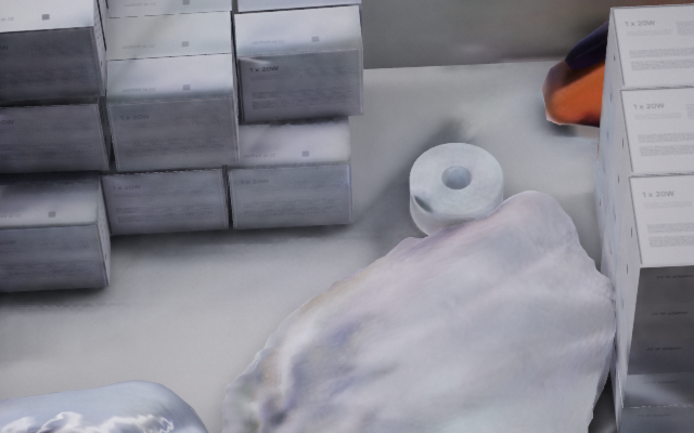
depth reading for the box seen at (307, 65)	182 centimeters
viewer distance to the point at (207, 138)	181 centimeters
the point at (666, 409) camera distance	174 centimeters
range to the point at (453, 314)	177 centimeters
range to the point at (46, 116)	179 centimeters
spatial distance the point at (666, 409) to the box seen at (307, 65)	38 centimeters
